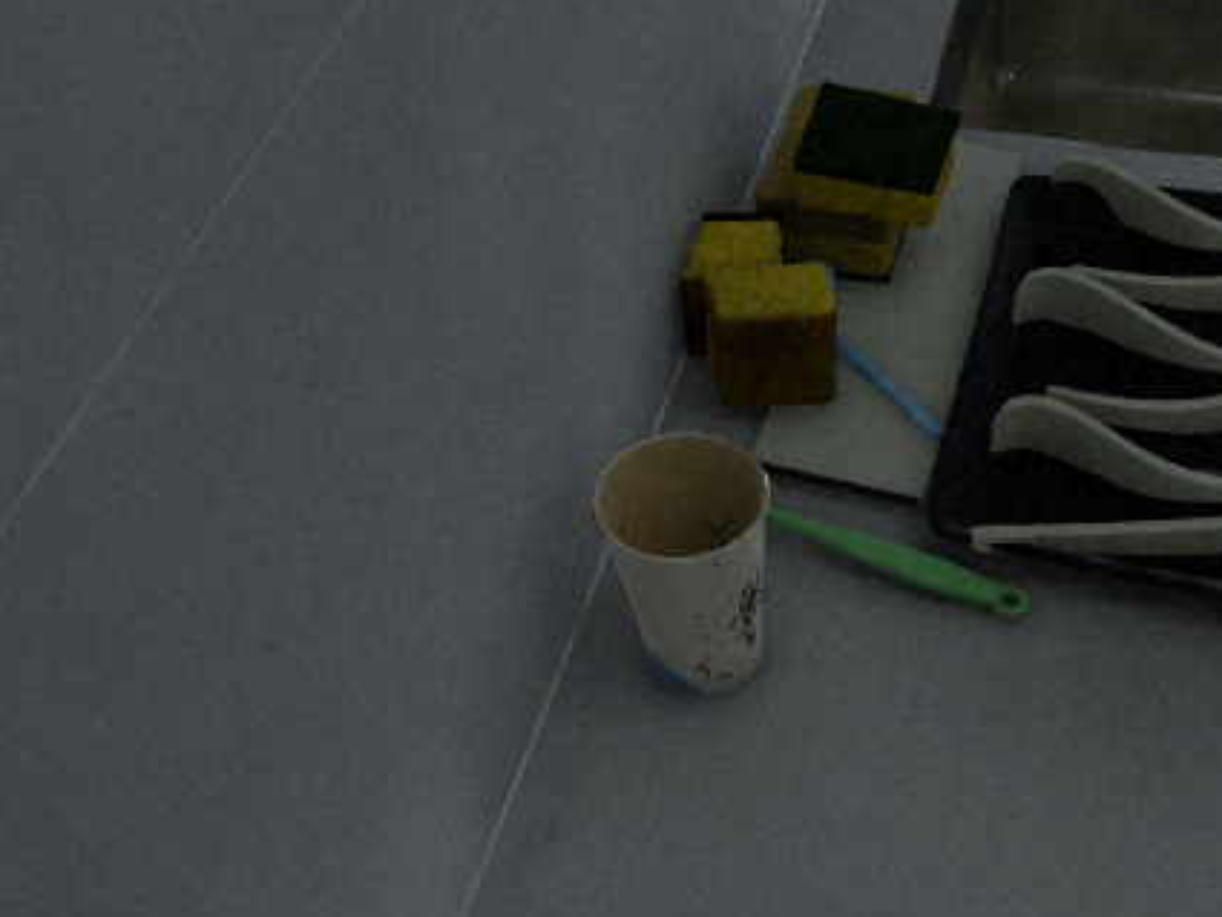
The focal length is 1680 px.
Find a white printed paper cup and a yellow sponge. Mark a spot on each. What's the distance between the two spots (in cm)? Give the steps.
White printed paper cup: at (714, 490), depth ~ 87.8 cm
Yellow sponge: at (760, 366), depth ~ 100.1 cm
Gap in the image plane ~ 8.9 cm
Depth gap = 100.1 - 87.8 = 12.3 cm
Distance = sqrt(gap in the image plane**2 + depth gap**2) = sqrt(8.9**2 + 12.3**2) = 15.2 cm
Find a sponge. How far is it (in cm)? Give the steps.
Pixel: (878, 145)
Edge pixels: (801, 140), (951, 175)
Apparent size = sqrt((951 - 801)**2 + (175 - 140)**2) = 154 px
True size ~ 9.5 cm
Depth = focal length * true size / apparent size = 1680 * 9.5 / 154 = 103.6 cm
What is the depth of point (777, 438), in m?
1.02
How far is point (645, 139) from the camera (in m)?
0.92
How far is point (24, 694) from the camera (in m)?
0.46
